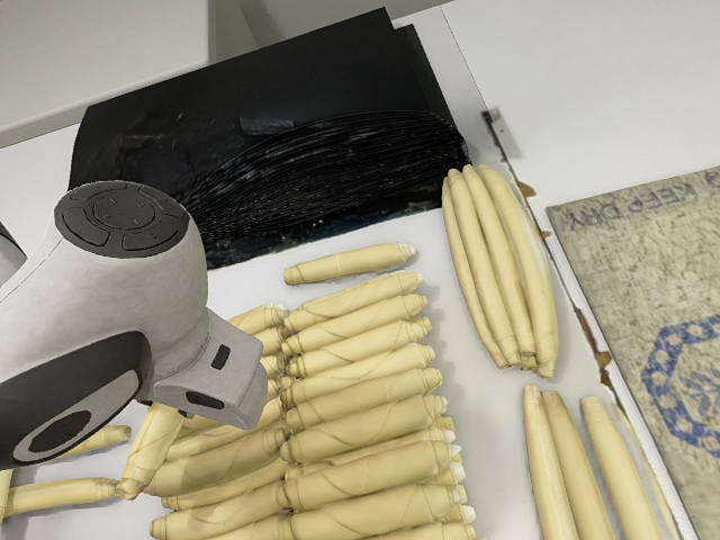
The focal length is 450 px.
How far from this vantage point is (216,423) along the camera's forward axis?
1.750 ft

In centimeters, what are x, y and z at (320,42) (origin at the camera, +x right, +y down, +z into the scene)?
(-7.6, -43.5, 85.2)

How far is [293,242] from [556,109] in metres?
0.48

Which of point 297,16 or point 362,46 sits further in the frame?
point 297,16

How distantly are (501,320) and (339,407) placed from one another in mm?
217

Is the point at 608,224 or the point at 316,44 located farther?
the point at 316,44

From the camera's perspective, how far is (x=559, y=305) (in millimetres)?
567

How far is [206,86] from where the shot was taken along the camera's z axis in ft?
2.83

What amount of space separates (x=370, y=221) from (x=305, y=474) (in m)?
0.37

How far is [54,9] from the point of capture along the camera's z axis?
1.30m

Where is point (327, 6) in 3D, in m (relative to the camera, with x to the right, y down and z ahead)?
(-0.123, -1.013, 1.715)

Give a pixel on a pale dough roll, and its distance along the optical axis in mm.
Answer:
(164, 484), 517 mm

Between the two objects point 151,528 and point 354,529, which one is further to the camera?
point 151,528

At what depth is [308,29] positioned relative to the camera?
177.8 cm

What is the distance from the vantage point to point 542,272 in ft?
1.81

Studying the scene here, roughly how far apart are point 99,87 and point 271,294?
0.76 m

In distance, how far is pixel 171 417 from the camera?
46.4 cm

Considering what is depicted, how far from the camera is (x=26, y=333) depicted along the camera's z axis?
0.23 m
